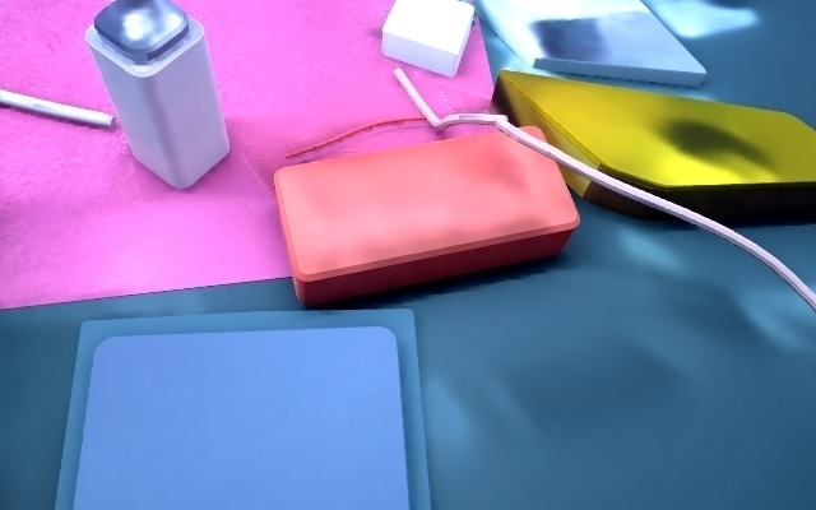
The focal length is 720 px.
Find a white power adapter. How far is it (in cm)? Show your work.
Location: (431, 40)
Edges: (387, 16), (466, 43)
Apparent size = √((466 − 387)² + (43 − 16)²) = 83 px
True size ≈ 6.0 cm
Depth = focal length × true size ÷ apparent size = 720 × 6.0 ÷ 83 = 52.0 cm
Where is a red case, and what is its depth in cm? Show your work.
Location: (426, 216)
Edges: (284, 238), (564, 182)
Apparent size = √((564 − 284)² + (238 − 182)²) = 286 px
True size ≈ 17.5 cm
Depth = focal length × true size ÷ apparent size = 720 × 17.5 ÷ 286 = 44.1 cm
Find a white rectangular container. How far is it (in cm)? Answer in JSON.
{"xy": [176, 130], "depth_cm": 42.2}
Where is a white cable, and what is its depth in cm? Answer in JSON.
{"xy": [547, 151], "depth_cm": 41.9}
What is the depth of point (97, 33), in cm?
38.0
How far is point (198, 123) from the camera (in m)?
0.435
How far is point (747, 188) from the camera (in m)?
0.462
